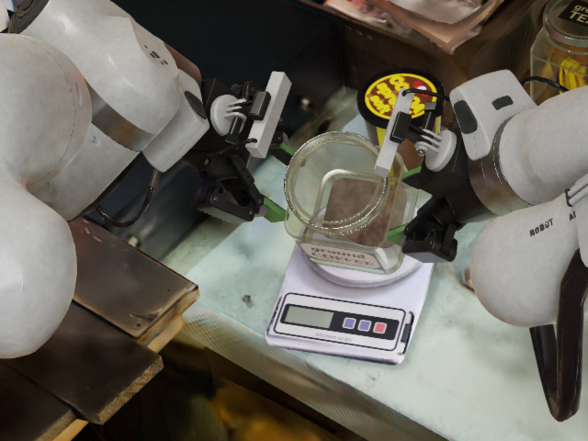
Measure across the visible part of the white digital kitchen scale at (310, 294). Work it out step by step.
Real span: about 15.1 cm
Edge pixels: (279, 291), (419, 313)
Span in pixels = sqrt((419 - 279)^2 + (313 - 291)^2) = 142 px
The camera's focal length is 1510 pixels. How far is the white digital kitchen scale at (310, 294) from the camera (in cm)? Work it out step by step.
Depth = focal length * real span / span in pixels = 1510 * 15.1 / 142 = 160.6 cm
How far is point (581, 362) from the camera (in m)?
1.187
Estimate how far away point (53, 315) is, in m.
0.917
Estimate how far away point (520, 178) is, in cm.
128.0
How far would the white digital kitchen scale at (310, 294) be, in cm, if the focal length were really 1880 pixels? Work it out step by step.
Depth = focal length * real span / span in pixels = 1880 * 15.1 / 142 = 199.9 cm
